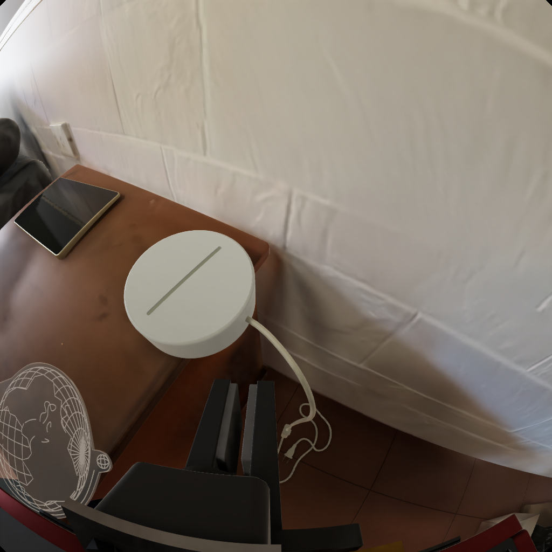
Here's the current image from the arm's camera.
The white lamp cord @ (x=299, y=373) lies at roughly 178 millimetres from the camera.
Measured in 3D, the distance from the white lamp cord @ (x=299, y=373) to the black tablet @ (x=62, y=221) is 346 millimetres.
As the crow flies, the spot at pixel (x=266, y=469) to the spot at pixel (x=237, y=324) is 122 millimetres.
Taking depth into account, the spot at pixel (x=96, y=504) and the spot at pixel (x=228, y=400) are 733 millimetres apart.
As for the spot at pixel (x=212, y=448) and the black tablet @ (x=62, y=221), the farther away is the black tablet @ (x=62, y=221).
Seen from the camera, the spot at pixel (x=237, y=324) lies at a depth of 180 millimetres.
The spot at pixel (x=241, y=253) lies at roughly 204 millimetres from the camera.
